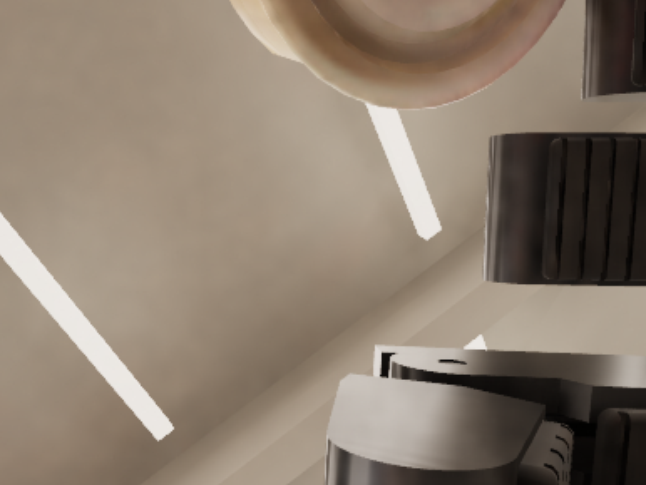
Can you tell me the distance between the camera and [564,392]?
2.77 inches

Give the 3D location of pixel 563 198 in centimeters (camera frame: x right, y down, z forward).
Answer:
(3.5, -0.6, 11.4)

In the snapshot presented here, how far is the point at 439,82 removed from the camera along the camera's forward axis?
0.407 feet

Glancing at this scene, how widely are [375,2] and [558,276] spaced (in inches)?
1.91

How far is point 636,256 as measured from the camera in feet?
0.37

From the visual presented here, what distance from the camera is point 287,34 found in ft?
0.35

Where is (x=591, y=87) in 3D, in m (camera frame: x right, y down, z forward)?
(0.044, -0.025, 0.130)

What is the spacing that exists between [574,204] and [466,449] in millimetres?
72

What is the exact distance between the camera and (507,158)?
0.384 ft

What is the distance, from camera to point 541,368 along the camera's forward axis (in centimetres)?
7.5

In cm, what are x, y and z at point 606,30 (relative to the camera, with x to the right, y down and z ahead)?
(4.5, -3.3, 12.8)

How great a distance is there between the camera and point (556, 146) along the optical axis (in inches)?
4.44

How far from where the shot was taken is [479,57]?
127mm

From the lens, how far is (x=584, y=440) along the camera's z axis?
80 millimetres
